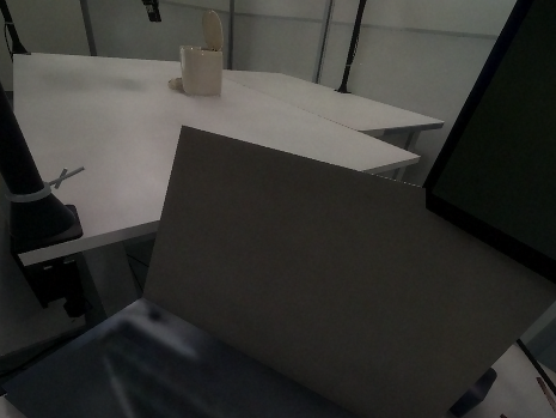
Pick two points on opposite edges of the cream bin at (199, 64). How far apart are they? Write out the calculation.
Real size ≈ 13.9 cm
Edges: (179, 53), (222, 53)
Size in the image = 222 − 179 = 43 px
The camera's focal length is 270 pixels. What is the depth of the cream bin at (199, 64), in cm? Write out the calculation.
Distance from the camera = focal length × real size / size in the image = 270 × 13.9 / 43 = 87.3 cm
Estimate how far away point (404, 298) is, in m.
0.185
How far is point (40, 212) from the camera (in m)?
0.289
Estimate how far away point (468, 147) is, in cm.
14.4
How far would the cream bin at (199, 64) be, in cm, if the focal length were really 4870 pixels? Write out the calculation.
Distance from the camera = focal length × real size / size in the image = 4870 × 13.9 / 43 = 1574.3 cm
